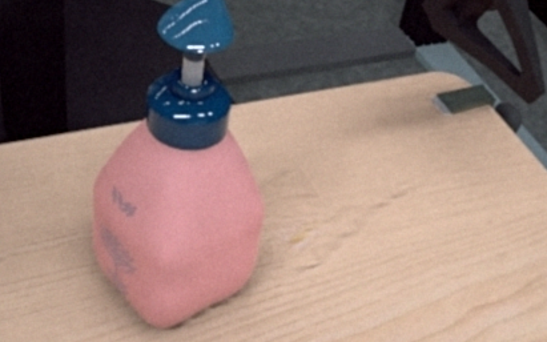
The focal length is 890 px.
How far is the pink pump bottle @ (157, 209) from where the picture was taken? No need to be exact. About 42cm.
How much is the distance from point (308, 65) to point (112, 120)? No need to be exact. It's about 60cm.
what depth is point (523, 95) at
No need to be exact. Its depth is about 47cm.
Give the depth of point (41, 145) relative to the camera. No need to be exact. 57cm from the camera.
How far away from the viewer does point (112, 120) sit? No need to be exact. Close to 115cm.
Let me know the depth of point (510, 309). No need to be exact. About 52cm.
